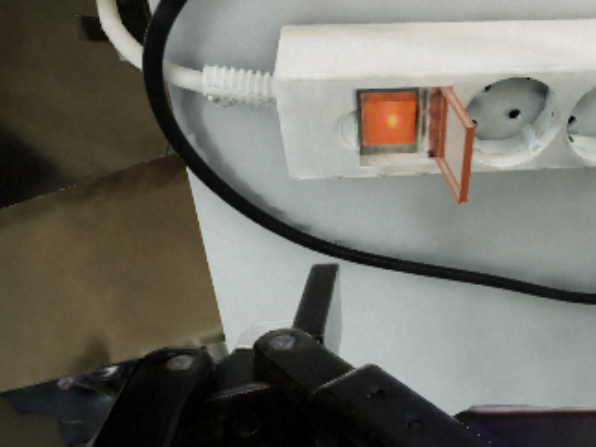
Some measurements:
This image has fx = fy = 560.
What is the depth value of pixel (414,394)? Report lengths in millimetres. Digits only. -> 87
How much greater is the camera distance to pixel (98,146) than to pixel (192,364)? Report lengths in millimetres. Digits only. -> 1088
Find the distance between pixel (45,26) and the camera. Report lengths in millimetres. Digits only. -> 1039
Measure how far the white power strip located at (349,76) and pixel (98,146) are from each other. Report lengths in millimetres. Digits only. -> 1082
Depth to pixel (388,144), please. Report lengths in millimetres. Digits only. -> 221
